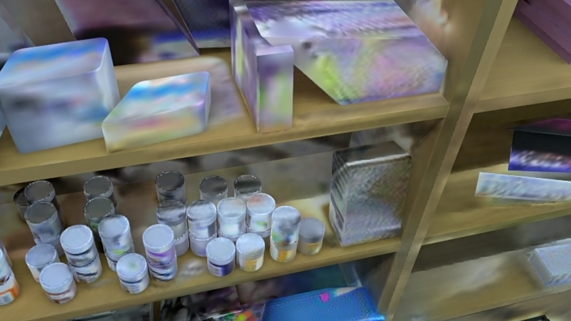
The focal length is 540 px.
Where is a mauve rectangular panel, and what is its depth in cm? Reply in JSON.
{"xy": [149, 26], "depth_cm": 84.1}
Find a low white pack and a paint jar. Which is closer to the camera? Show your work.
Low white pack: at (146, 115), depth ≈ 71.0 cm
Paint jar: at (222, 267), depth ≈ 98.5 cm
Depths: 71.0 < 98.5
Closer to the camera: low white pack
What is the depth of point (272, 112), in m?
0.754
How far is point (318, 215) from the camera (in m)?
1.124
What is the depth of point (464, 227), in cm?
111.2
